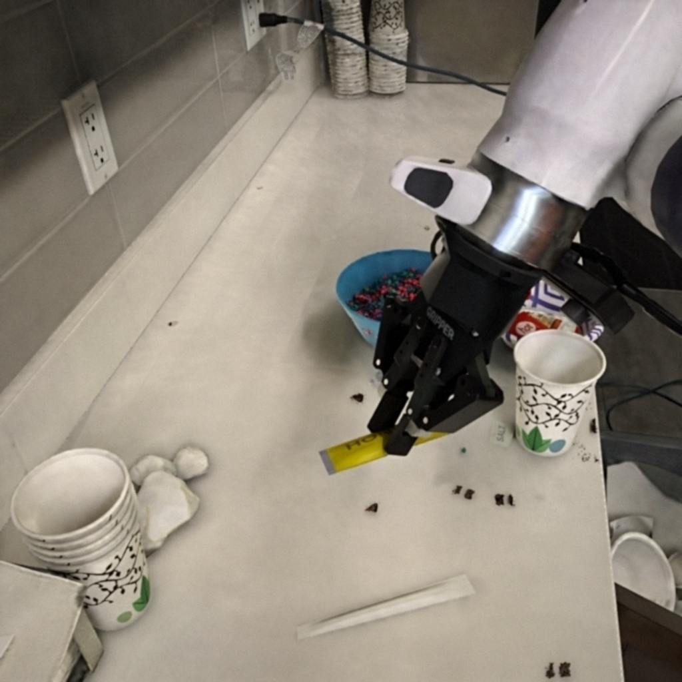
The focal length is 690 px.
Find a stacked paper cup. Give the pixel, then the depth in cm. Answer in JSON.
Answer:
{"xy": [72, 489], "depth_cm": 58.2}

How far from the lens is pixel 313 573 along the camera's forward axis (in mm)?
640

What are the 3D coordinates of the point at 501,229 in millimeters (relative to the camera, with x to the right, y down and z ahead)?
(102, -71, 441)

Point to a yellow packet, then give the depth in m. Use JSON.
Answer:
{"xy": [364, 453], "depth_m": 0.541}

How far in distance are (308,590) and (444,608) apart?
4.79 inches

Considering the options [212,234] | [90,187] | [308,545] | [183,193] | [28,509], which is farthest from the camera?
[212,234]

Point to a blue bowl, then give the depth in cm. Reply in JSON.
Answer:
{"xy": [415, 258], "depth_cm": 95.7}

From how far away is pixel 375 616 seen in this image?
60.1cm

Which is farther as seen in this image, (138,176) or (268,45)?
(268,45)

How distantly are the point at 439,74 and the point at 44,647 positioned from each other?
60.53 inches

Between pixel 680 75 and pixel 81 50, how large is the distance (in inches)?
24.98

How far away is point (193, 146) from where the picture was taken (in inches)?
42.92

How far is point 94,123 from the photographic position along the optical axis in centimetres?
80.5

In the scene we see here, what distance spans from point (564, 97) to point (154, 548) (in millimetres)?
524

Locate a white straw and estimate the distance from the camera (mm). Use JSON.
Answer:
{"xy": [453, 585], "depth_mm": 621}

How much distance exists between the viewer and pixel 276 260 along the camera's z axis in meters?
1.08

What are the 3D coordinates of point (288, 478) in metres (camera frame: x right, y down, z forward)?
(-0.055, 0.145, 0.731)

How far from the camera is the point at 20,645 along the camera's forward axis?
475mm

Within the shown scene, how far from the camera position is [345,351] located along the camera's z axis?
892mm

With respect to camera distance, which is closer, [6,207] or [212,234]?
[6,207]

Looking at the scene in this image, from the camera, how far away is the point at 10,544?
2.234 feet
